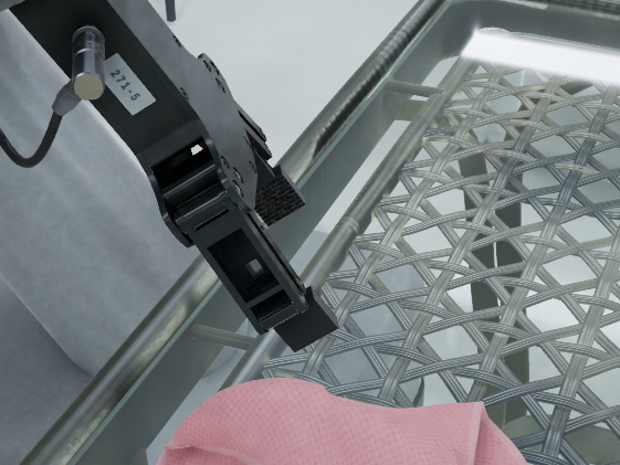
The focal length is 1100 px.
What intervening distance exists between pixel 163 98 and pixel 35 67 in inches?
28.29

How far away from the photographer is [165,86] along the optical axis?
338mm

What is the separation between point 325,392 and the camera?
453 mm

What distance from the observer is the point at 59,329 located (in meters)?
1.063

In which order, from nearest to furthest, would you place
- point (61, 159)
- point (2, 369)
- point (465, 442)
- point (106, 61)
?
point (106, 61) < point (465, 442) < point (61, 159) < point (2, 369)

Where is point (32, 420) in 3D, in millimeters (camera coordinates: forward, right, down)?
(1041, -262, 178)

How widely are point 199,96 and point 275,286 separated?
0.067 metres

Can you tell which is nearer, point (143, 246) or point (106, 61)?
point (106, 61)

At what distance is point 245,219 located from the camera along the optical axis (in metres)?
0.344

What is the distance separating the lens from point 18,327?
3.759ft

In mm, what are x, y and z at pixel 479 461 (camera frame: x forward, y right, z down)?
(476, 73, 98)

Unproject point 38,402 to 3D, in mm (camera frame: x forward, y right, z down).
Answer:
(1059, -262, 164)

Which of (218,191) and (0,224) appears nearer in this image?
(218,191)

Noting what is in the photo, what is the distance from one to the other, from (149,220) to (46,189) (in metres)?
0.105

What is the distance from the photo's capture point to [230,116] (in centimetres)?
38.7

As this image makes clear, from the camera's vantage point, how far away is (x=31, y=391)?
1.071 m

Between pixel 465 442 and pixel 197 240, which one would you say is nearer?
pixel 197 240

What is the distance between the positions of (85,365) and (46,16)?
2.623 feet

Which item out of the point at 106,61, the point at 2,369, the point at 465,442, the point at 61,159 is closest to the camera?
the point at 106,61

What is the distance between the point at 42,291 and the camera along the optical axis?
1.038 meters

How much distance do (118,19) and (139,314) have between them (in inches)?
29.15

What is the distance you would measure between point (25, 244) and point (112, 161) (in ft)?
0.369

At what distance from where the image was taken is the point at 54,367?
1.097 metres
